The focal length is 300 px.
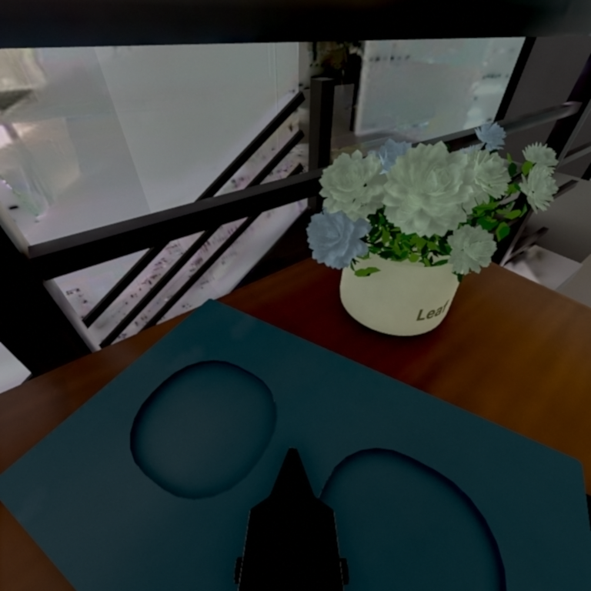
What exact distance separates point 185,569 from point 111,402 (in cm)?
9.2

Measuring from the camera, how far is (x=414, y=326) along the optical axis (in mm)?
267

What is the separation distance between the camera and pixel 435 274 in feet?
0.756

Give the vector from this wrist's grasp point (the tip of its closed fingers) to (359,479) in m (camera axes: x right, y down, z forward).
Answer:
(0.031, 0.023, 0.015)

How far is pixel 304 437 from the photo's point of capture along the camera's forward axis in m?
0.153

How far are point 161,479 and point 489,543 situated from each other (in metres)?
0.145

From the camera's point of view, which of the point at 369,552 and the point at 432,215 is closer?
the point at 369,552

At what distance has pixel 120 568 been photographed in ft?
0.380

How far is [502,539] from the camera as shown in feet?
0.401

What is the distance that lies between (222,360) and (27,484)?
10.3 cm

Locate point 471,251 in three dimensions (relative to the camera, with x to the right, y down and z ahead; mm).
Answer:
(117, -30, 200)

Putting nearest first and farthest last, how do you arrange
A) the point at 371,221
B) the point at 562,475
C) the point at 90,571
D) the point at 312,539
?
the point at 312,539 → the point at 90,571 → the point at 562,475 → the point at 371,221

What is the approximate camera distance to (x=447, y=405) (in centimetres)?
16.6

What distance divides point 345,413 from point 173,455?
0.295 feet

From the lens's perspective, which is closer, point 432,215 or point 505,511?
point 505,511

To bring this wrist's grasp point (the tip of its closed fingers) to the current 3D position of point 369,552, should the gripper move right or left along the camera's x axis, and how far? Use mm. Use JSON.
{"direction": "right", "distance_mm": 31}

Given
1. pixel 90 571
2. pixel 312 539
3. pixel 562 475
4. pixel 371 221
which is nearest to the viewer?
pixel 312 539

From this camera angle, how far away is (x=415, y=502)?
13.4 centimetres

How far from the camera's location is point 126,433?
155mm

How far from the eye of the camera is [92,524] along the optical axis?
0.126 meters

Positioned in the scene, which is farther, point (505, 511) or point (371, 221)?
point (371, 221)

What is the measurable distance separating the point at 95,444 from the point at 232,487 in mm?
74

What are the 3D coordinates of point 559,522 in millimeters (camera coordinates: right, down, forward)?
(111, 96, 126)

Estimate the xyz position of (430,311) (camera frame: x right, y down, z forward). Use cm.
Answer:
(11.6, 1.4, 25.8)

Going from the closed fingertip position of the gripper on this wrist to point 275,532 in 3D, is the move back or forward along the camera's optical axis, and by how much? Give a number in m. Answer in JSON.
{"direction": "back", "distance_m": 0.045}

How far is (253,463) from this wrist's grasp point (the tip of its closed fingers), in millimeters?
33

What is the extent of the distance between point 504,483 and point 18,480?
0.734 ft
